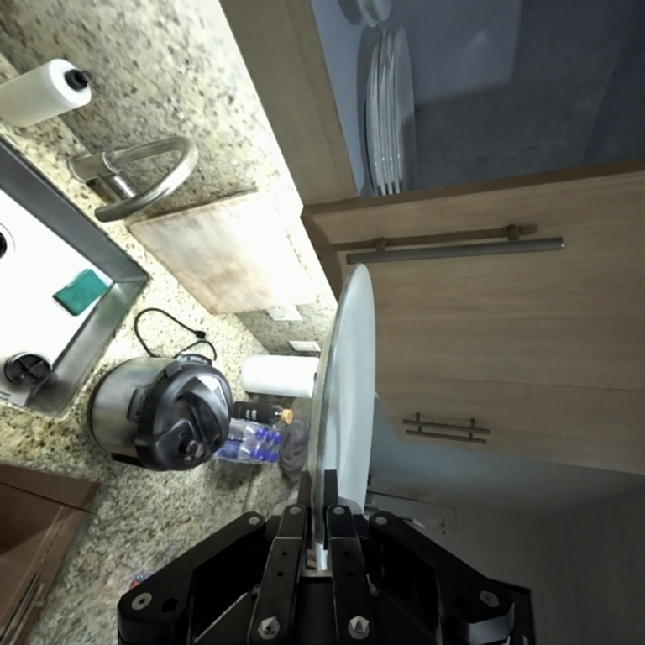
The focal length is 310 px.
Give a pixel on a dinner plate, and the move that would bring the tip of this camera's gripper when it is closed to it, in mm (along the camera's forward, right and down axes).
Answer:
(329, 421), offset (54, 8, -22)

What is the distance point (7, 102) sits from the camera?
1.745 ft

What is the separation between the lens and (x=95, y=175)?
0.665m

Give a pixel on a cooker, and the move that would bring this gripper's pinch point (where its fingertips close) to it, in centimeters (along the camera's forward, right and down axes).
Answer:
[169,430], offset (41.4, -29.2, 10.9)

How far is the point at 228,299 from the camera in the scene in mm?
977

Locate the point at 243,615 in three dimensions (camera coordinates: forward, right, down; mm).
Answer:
(102, -25, 95)

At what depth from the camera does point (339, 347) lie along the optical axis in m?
0.271

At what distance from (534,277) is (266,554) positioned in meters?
0.377

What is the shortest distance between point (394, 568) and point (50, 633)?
918 millimetres

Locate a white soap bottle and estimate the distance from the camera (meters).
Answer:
(30, 99), 0.516 meters

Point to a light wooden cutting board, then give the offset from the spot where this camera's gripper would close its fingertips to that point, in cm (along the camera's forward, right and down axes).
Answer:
[229,275], offset (69.4, -25.9, -23.2)

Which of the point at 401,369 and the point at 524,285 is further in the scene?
the point at 401,369

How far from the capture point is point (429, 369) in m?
0.597

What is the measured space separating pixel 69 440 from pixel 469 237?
837 mm

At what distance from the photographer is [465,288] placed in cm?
39.5

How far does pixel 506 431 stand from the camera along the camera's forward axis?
0.793 meters

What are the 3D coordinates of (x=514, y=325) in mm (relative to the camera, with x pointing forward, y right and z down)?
(435, 266, 4)

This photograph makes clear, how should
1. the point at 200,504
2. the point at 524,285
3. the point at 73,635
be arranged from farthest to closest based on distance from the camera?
1. the point at 200,504
2. the point at 73,635
3. the point at 524,285

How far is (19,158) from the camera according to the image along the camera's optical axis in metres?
0.601

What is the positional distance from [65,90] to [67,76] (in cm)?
2.0

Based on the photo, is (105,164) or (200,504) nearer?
(105,164)
